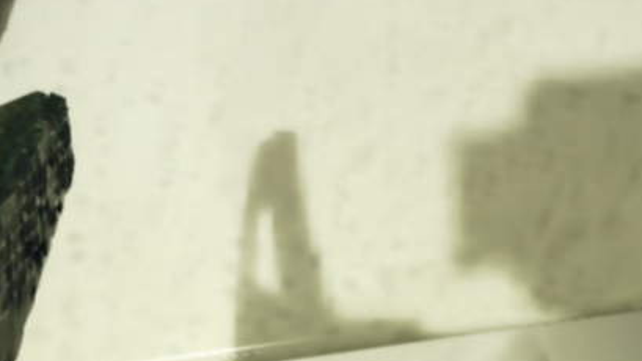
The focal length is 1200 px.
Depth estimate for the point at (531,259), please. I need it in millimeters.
218
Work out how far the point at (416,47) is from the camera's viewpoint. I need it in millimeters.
225
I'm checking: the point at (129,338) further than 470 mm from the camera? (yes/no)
no
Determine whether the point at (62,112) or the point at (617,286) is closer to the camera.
point at (62,112)
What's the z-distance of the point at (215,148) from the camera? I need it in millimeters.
225
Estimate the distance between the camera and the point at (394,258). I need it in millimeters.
220
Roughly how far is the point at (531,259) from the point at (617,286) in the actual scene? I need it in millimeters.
16
